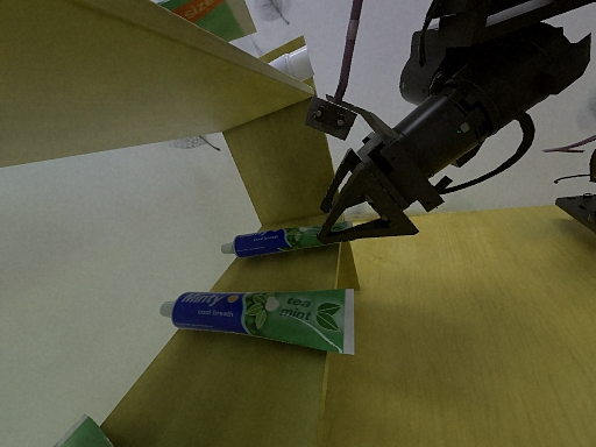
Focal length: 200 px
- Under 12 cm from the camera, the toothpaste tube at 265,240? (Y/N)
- N
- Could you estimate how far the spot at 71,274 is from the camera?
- That's 19.1 cm.
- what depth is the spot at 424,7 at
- Maybe 38.4 cm.
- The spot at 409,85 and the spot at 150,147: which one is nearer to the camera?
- That's the spot at 409,85.
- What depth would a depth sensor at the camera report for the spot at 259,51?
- Roughly 51.0 cm from the viewpoint.
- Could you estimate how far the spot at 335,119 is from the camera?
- About 15.5 cm from the camera.
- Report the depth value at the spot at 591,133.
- About 38.2 cm.
